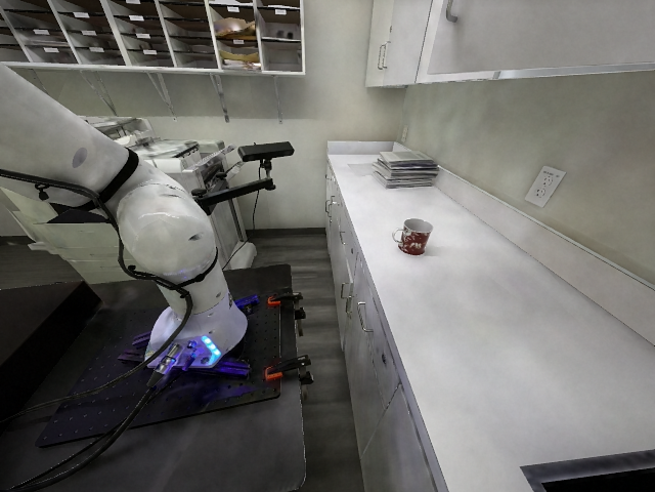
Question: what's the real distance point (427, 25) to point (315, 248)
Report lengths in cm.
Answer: 170.1 centimeters

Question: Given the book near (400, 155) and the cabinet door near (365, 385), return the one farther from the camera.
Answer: the book

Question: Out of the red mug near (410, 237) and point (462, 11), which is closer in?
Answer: point (462, 11)

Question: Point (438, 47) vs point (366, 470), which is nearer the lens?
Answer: point (438, 47)

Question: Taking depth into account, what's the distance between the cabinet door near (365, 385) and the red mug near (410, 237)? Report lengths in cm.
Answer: 52.6 centimeters

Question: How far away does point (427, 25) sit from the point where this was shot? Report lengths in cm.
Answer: 78.2 centimeters

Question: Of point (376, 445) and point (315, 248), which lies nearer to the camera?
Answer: point (376, 445)

